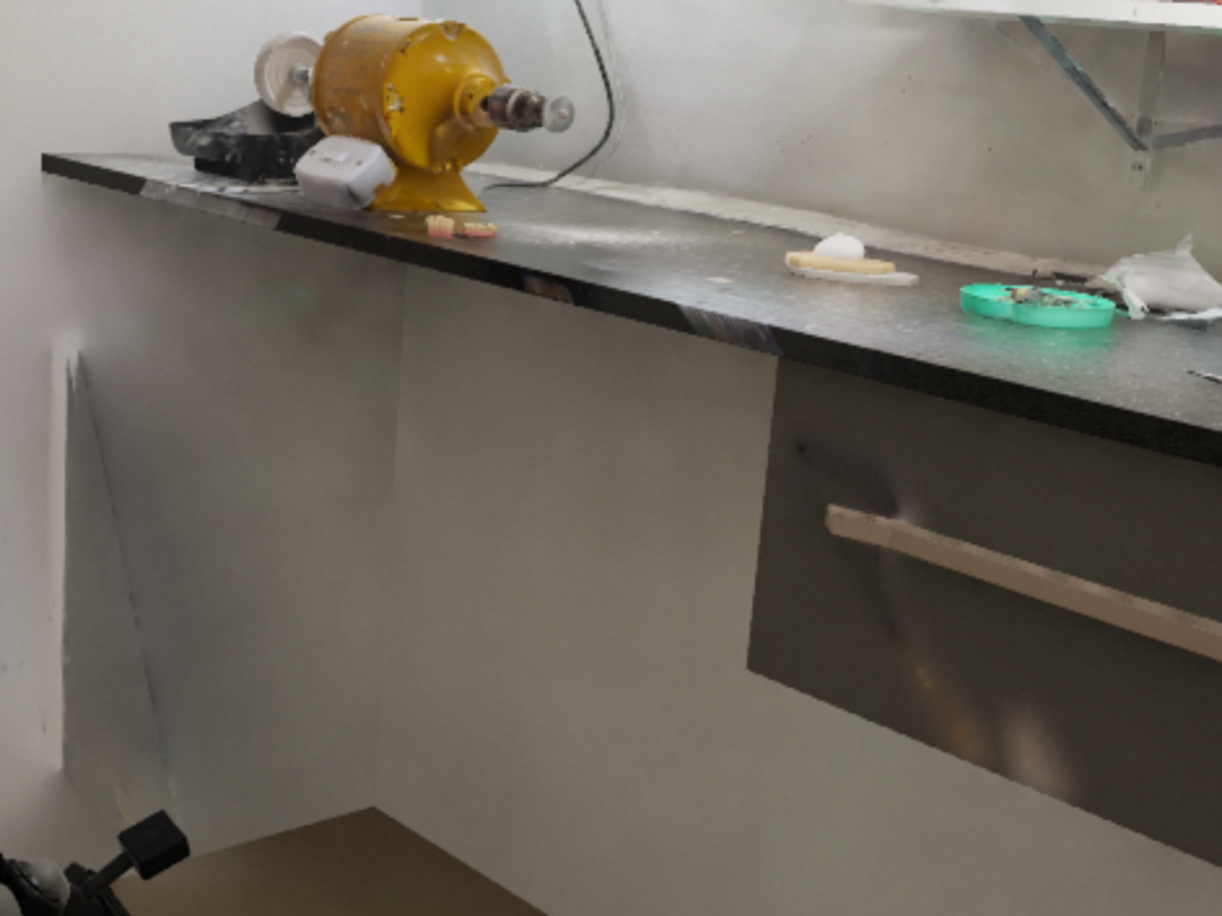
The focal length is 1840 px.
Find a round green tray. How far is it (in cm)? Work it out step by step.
Pixel: (1005, 310)
Endpoints: (960, 297), (1111, 316)
Apparent span = √((1111 - 960)² + (316 - 297)²) = 152 px
Physical span ≈ 11.0 cm
Depth = focal length · physical span / apparent span = 1840 · 11.0 / 152 = 133.2 cm
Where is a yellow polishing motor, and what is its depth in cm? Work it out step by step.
Pixel: (439, 73)
Endpoints: (389, 212), (418, 18)
Apparent span = √((418 - 389)² + (212 - 18)²) = 196 px
Physical span ≈ 18.0 cm
Depth = focal length · physical span / apparent span = 1840 · 18.0 / 196 = 169.0 cm
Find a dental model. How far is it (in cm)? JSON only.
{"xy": [831, 260], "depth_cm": 149.8}
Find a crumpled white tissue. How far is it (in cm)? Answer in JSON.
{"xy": [1179, 276], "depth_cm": 144.4}
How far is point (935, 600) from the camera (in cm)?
118.0
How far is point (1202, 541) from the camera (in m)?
1.040
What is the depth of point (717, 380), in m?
1.961
